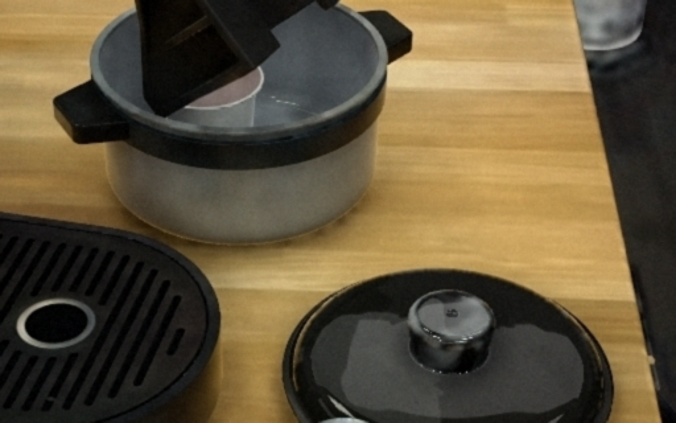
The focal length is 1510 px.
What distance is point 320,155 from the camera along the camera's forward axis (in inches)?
23.81

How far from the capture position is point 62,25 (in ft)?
2.56

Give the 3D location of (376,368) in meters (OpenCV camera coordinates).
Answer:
(0.014, 0.056, 0.541)

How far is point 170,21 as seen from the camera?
1.909 feet

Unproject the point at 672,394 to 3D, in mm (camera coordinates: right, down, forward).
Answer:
(367, 200, 1651)

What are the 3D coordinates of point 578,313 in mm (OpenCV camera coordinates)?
(95, 41, 597)

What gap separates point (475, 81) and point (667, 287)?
3.683ft

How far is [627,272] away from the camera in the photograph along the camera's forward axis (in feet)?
2.03

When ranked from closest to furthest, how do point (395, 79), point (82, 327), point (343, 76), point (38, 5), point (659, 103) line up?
point (82, 327)
point (343, 76)
point (395, 79)
point (38, 5)
point (659, 103)

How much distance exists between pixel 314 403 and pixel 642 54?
1817 millimetres

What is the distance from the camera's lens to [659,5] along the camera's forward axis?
239.1 centimetres

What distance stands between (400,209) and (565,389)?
5.63 inches

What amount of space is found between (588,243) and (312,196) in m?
0.12

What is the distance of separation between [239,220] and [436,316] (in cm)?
11.1

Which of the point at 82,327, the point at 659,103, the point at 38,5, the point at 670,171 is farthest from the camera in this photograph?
the point at 659,103

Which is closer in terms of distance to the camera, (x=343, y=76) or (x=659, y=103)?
(x=343, y=76)

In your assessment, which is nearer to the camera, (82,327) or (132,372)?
(132,372)

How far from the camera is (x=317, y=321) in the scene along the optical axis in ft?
1.85

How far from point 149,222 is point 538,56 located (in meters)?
0.24

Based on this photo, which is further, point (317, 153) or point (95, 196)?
point (95, 196)

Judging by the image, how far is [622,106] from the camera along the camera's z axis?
2.14 metres

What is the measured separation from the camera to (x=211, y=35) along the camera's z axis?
57.5 cm

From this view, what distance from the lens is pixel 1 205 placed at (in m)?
0.65
